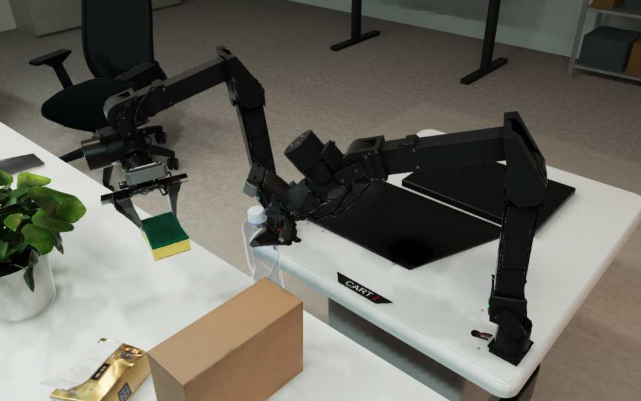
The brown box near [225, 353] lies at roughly 0.838 m from the camera.
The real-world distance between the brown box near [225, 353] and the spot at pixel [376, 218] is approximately 0.665 m.
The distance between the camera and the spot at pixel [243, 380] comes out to 0.894 m.
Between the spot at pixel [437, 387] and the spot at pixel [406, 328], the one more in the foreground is the spot at pixel [406, 328].
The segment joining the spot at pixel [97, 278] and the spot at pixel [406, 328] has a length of 0.684 m.
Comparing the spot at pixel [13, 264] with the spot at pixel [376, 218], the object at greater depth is the spot at pixel [376, 218].
